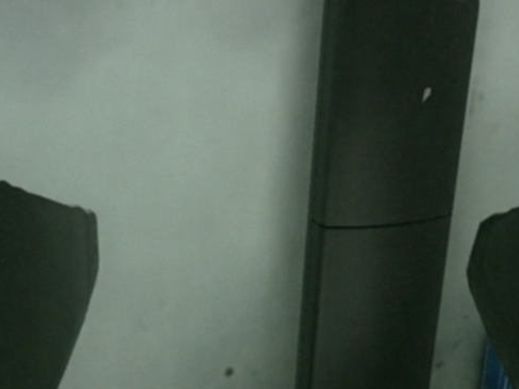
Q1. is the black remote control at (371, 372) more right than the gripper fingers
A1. yes

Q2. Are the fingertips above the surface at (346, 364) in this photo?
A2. Yes.

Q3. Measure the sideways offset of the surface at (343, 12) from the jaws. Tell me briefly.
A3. 14 mm right, roughly.

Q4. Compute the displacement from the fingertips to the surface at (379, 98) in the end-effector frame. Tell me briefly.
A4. 22 mm right, 0 mm up and 42 mm forward.

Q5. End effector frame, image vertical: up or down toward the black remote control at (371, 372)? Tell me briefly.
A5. Looks like down.

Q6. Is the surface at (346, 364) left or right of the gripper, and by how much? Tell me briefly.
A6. 17 mm right, more or less.

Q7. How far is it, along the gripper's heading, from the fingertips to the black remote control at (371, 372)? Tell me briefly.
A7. About 26 mm, forward only.

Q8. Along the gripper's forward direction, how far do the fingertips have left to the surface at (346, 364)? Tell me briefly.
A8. Looks like 25 mm.

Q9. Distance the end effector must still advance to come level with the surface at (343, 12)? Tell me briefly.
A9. Something like 45 mm.

